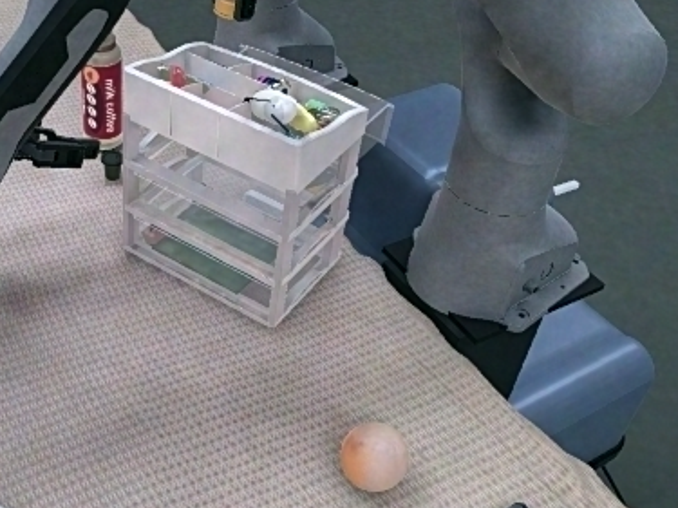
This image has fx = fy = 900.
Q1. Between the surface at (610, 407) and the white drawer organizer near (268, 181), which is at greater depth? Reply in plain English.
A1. When the surface at (610, 407) and the white drawer organizer near (268, 181) are compared by camera distance, the farther is the surface at (610, 407).

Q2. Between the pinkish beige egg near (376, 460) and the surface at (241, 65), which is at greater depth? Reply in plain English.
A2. When the pinkish beige egg near (376, 460) and the surface at (241, 65) are compared by camera distance, the farther is the surface at (241, 65).

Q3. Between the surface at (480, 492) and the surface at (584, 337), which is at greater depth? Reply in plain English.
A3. When the surface at (480, 492) and the surface at (584, 337) are compared by camera distance, the farther is the surface at (584, 337).

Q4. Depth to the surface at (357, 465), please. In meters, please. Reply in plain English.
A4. The depth of the surface at (357, 465) is 0.814 metres.

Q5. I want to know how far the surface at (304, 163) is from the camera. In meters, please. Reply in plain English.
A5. The depth of the surface at (304, 163) is 0.851 metres.

